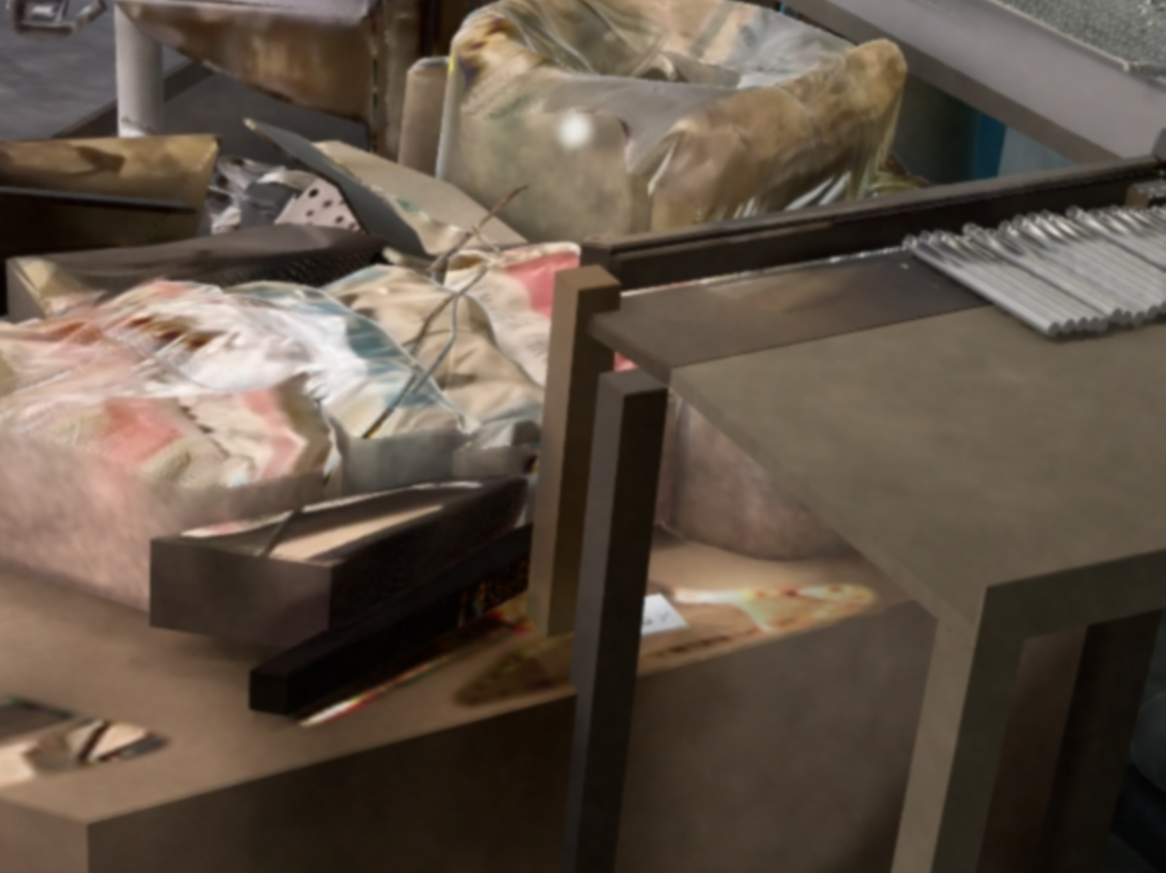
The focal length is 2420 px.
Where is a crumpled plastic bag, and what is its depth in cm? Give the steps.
Location: (199, 344)
Edges: (100, 327), (332, 354)
Size in the image = √((332 − 100)² + (354 − 327)²) = 234 px
True size ≈ 15.8 cm
Depth = focal length × true size ÷ size in the image = 2420 × 15.8 ÷ 234 = 163.4 cm
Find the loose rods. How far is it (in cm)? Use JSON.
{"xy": [1108, 278], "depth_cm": 151.5}
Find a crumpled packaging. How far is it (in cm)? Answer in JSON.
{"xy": [219, 453], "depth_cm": 149.8}
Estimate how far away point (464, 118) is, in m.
1.83
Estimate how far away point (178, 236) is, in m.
1.93
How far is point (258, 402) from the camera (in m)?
1.55
